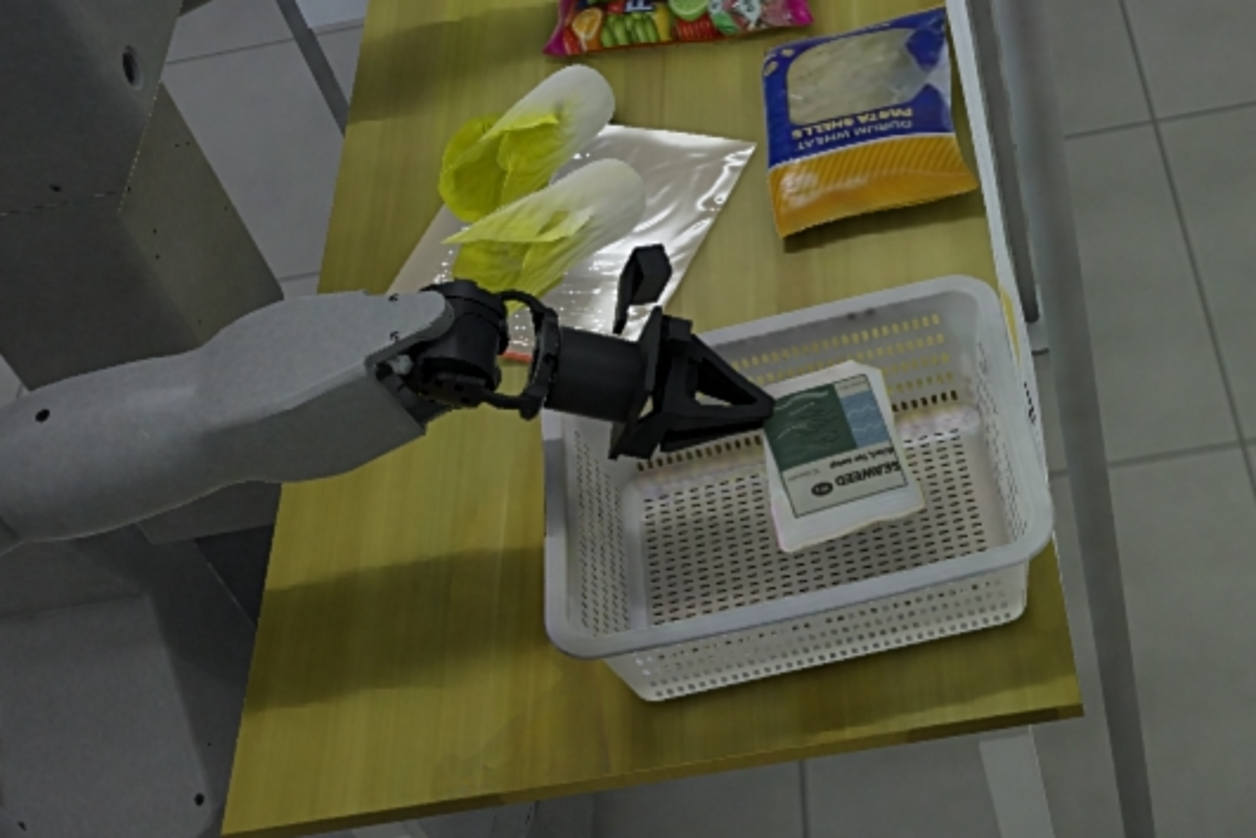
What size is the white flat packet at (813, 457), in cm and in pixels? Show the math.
True size ≈ 9.5 cm
Edge pixels: (766, 473), (898, 431)
Size in pixels = √((898 - 766)² + (473 - 431)²) = 139 px
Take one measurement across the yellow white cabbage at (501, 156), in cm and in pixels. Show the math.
True size ≈ 17.8 cm
Edge pixels: (440, 190), (612, 95)
Size in pixels = √((612 - 440)² + (190 - 95)²) = 196 px
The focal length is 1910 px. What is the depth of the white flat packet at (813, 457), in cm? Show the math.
Depth = focal length · true size / size in pixels = 1910 · 9.5 / 139 = 130.5 cm
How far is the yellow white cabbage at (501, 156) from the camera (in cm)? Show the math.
Depth = focal length · true size / size in pixels = 1910 · 17.8 / 196 = 173.5 cm
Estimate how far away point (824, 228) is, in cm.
162.2
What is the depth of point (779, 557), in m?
1.39
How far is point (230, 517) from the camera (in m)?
1.71
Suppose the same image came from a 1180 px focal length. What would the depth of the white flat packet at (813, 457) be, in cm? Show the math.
Depth = focal length · true size / size in pixels = 1180 · 9.5 / 139 = 80.6 cm
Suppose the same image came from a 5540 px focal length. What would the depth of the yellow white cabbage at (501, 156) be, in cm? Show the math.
Depth = focal length · true size / size in pixels = 5540 · 17.8 / 196 = 503.1 cm
